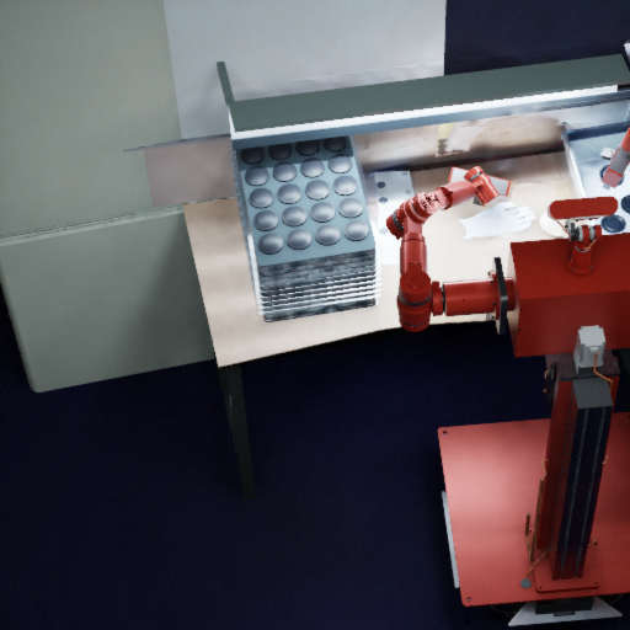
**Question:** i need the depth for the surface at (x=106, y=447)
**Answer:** 17.3 feet

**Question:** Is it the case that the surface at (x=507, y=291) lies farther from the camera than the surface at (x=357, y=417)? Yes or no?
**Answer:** no

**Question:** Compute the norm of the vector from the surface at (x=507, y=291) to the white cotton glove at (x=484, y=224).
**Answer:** 2.4 feet

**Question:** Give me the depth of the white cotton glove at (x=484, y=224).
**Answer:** 15.6 feet

